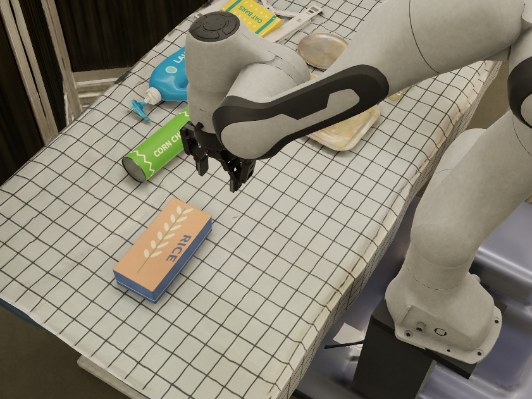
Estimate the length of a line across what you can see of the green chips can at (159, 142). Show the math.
Real size: about 6.6 cm
Opposite edges: (152, 134), (172, 158)
Size in the image = sqrt((172 - 152)^2 + (158 - 134)^2) = 31 px
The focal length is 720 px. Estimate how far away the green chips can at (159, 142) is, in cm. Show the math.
Distance from the camera = focal length * real size / size in the image = 720 * 6.6 / 31 = 153.3 cm
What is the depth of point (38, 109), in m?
1.83
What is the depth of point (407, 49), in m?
0.83
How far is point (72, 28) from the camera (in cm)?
232.0
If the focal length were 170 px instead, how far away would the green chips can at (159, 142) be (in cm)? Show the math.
Distance from the camera = focal length * real size / size in the image = 170 * 6.6 / 31 = 36.2 cm
